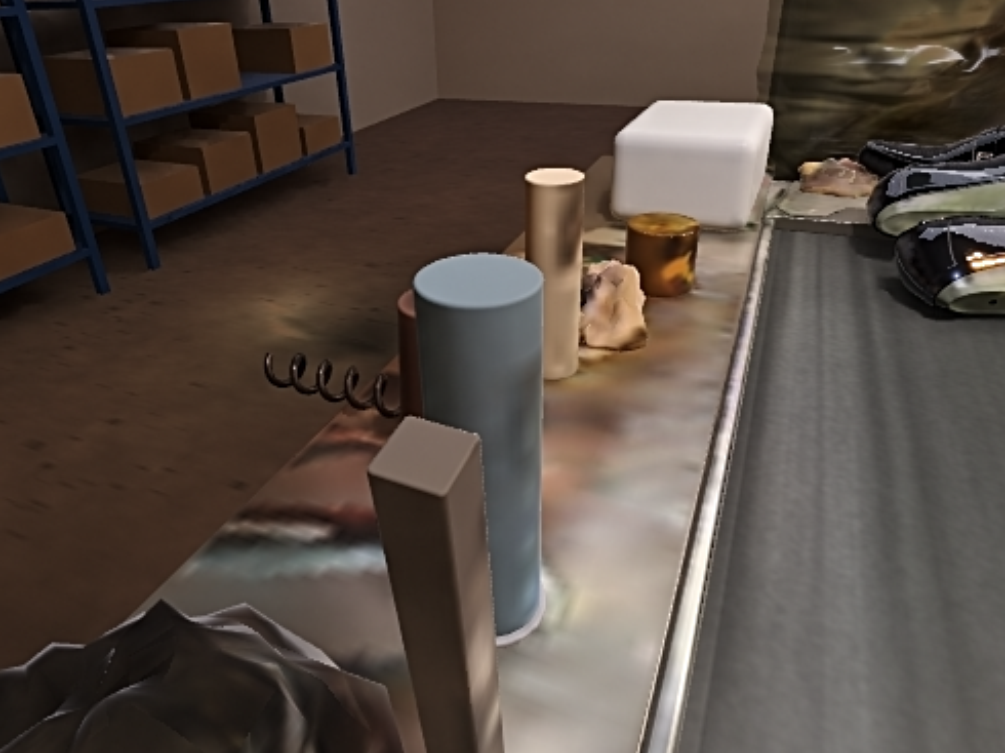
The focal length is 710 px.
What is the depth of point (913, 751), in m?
0.285
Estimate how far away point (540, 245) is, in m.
0.483
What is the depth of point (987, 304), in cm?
58.2
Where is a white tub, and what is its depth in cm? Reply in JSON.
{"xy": [725, 156], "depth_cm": 74.0}
